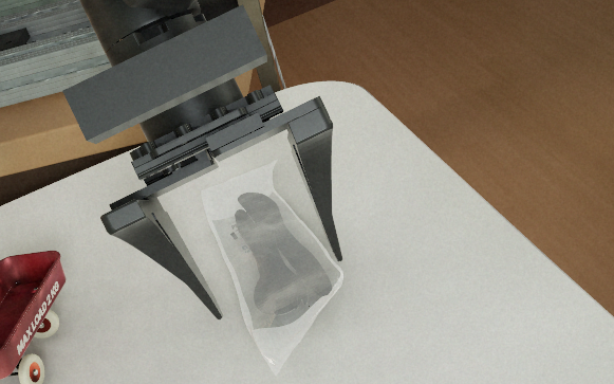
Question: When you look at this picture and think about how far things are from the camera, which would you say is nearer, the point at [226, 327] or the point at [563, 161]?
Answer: The point at [226, 327]

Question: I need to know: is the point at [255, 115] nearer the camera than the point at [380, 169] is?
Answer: Yes

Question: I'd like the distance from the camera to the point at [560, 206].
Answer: Roughly 1890 millimeters

